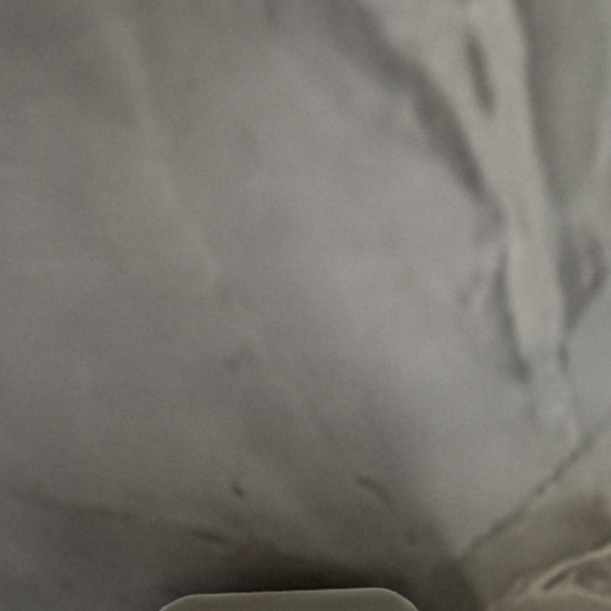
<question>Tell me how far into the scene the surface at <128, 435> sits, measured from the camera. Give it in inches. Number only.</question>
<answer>3.6</answer>
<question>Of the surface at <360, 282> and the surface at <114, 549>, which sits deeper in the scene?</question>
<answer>surface at <114, 549></answer>
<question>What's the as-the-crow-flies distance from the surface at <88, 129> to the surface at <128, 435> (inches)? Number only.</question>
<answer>1.8</answer>
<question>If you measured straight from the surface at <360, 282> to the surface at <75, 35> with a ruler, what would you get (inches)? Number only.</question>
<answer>1.7</answer>
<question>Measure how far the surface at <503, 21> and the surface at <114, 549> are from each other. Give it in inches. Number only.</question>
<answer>3.9</answer>
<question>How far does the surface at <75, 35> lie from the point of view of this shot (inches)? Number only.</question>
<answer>2.6</answer>
